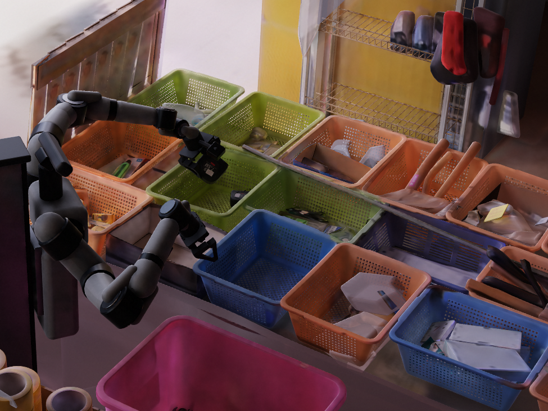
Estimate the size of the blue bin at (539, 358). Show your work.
Physical size ≈ 37.2 cm
Edge pixels: (399, 317), (538, 373)
Apparent size = √((538 − 399)² + (373 − 317)²) = 150 px
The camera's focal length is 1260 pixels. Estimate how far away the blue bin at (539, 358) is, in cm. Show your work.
Depth = focal length × physical size ÷ apparent size = 1260 × 37.2 ÷ 150 = 312.5 cm
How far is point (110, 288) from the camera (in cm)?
294.5
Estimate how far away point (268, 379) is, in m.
3.298
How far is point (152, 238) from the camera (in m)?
3.044
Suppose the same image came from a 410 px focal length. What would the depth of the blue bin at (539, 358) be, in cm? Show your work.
Depth = focal length × physical size ÷ apparent size = 410 × 37.2 ÷ 150 = 101.7 cm
